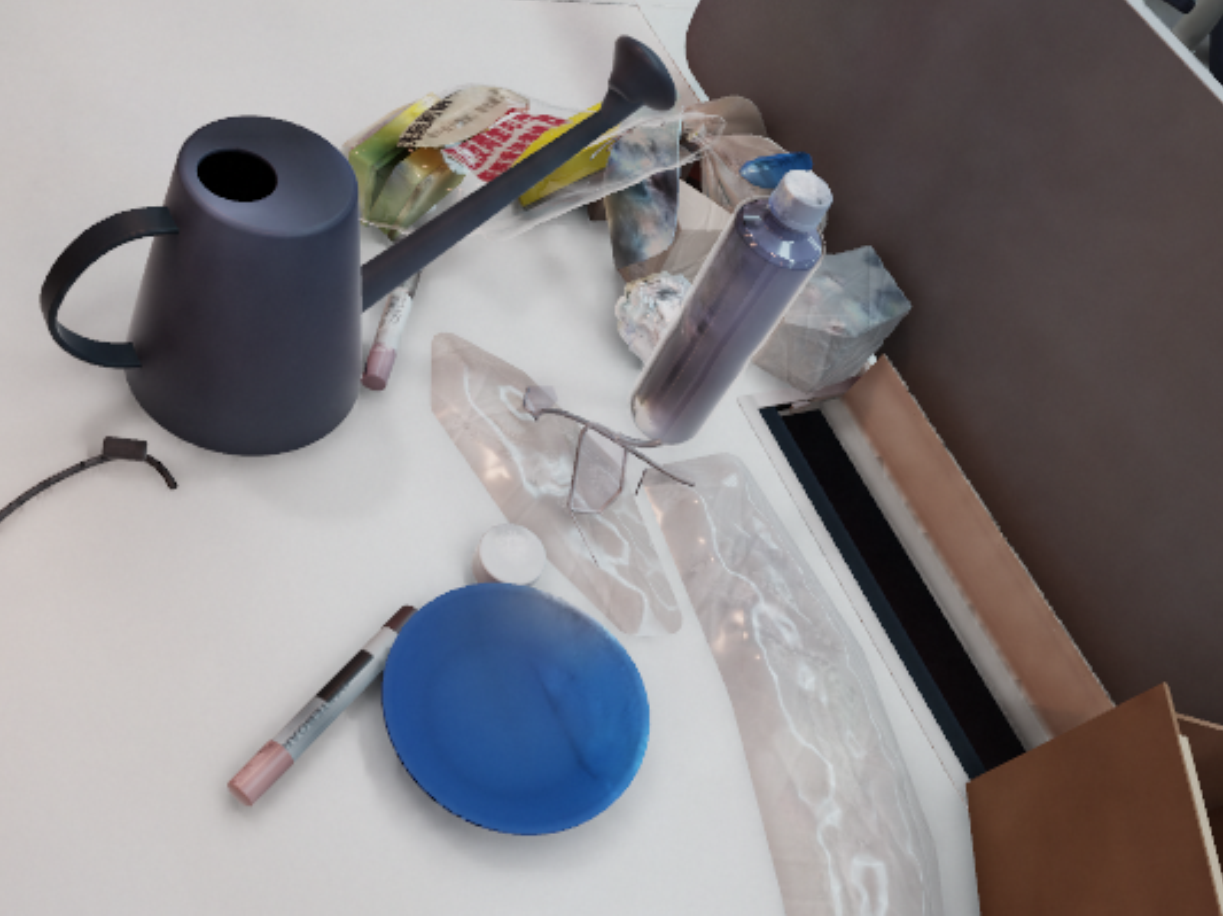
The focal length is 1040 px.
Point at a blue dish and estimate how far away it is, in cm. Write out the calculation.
Position in the image: (503, 710)
Opposite edges: (390, 647), (637, 771)
Apparent span = √((637 − 390)² + (771 − 647)²) = 276 px
True span ≈ 15.6 cm
Distance from the camera = focal length × true span ÷ apparent span = 1040 × 15.6 ÷ 276 = 58.8 cm
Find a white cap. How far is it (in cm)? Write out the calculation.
Position in the image: (524, 568)
Opposite edges: (475, 551), (545, 557)
Apparent span = √((545 − 475)² + (557 − 551)²) = 70 px
True span ≈ 4.5 cm
Distance from the camera = focal length × true span ÷ apparent span = 1040 × 4.5 ÷ 70 = 66.9 cm
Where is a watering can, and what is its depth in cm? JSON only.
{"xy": [267, 317], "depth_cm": 57.0}
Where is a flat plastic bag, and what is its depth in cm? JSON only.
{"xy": [843, 788], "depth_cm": 63.9}
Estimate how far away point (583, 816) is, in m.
0.563
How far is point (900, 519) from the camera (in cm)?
81.9
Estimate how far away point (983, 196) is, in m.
0.762
